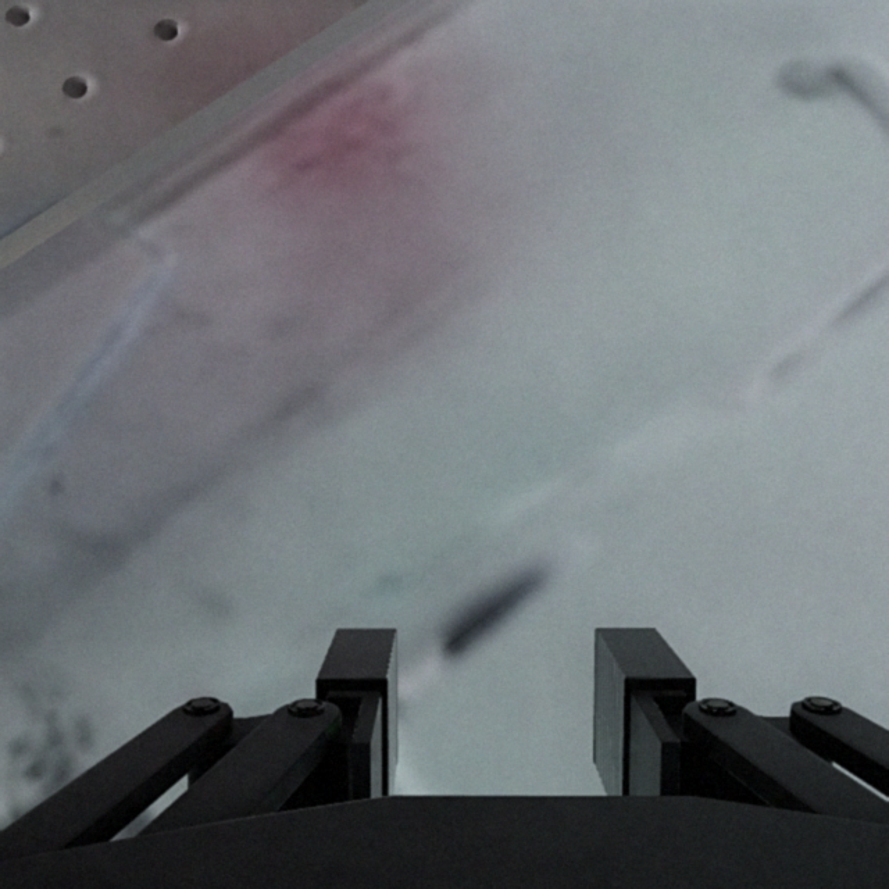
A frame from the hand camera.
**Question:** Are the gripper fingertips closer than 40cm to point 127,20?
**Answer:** yes

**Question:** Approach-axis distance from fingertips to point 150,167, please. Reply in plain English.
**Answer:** Around 10.0cm to go.

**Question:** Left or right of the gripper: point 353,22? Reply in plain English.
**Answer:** Confirmed: left.

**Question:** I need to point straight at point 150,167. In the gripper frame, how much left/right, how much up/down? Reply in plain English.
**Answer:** Move 7.5cm left and 8.9cm up.

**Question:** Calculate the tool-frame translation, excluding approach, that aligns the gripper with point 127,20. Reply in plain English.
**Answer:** Move 8.2cm left and 12.5cm up.

